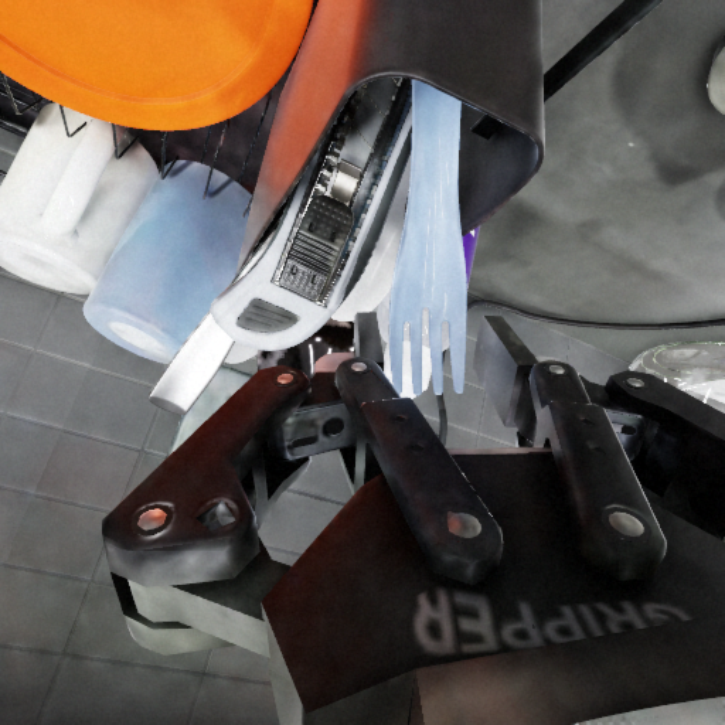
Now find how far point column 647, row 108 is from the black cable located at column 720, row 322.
263 millimetres.
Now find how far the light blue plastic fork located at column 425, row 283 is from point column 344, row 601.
119 millimetres.
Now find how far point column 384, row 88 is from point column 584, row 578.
144 millimetres.
